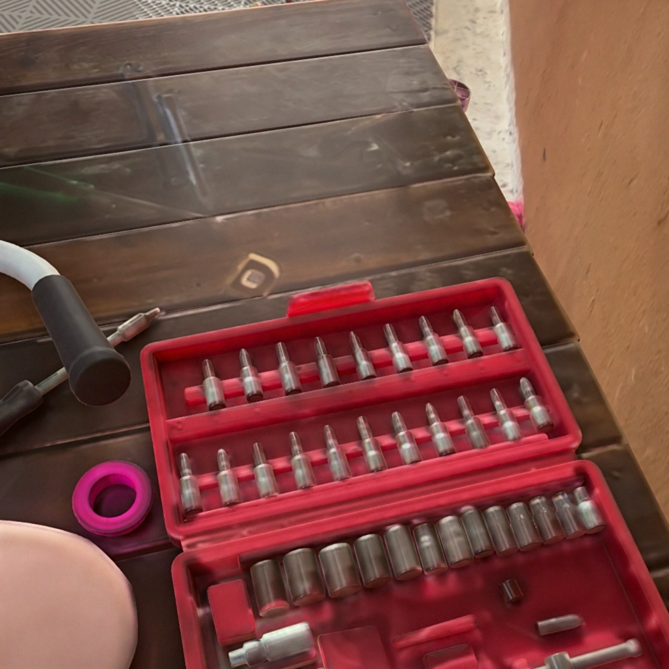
<question>Tell me how far into the scene the surface at (274, 507) sits, measured from the camera. Use a full sentence.</question>
<answer>The surface at (274, 507) appears at a camera distance of 44.2 centimetres.</answer>
<question>Going by depth from the camera, is the sliding bar at (624, 648) the nearer one relative to the surface at (247, 338)? Write 1 for yes and 0 for no.</question>
<answer>1</answer>
<question>Checking: how far is the black handled driver at (17, 407) from my camera right now? Use a full sentence.</question>
<answer>By my estimate, the black handled driver at (17, 407) is 47.4 centimetres from the camera.</answer>
<question>From where this photo was taken, how far away is the bit socket at (261, 473)? Use a full sentence.</question>
<answer>Along the camera's viewing axis, the bit socket at (261, 473) is 45.5 centimetres out.</answer>
<question>The surface at (656, 596) to the sliding bar at (624, 648), how far? Use a full sentence.</question>
<answer>The Euclidean distance from the surface at (656, 596) to the sliding bar at (624, 648) measures 3.2 centimetres.</answer>
<question>Camera distance of the surface at (458, 526)? Use a full sentence.</question>
<answer>From the lens, the surface at (458, 526) is about 44.1 centimetres away.</answer>
